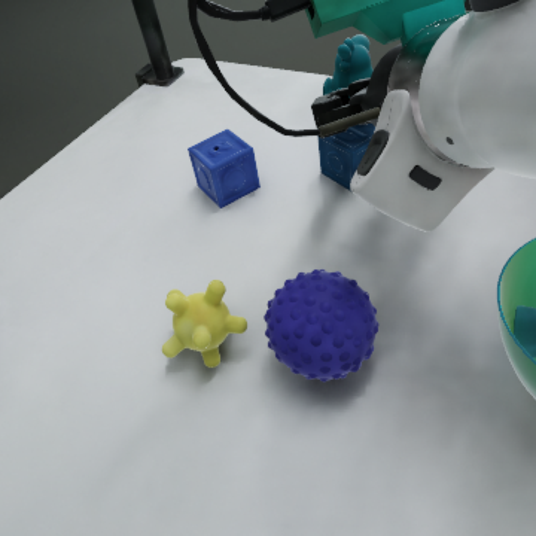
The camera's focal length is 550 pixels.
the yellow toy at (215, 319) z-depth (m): 0.434
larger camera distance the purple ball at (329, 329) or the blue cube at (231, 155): blue cube
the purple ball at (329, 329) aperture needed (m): 0.080
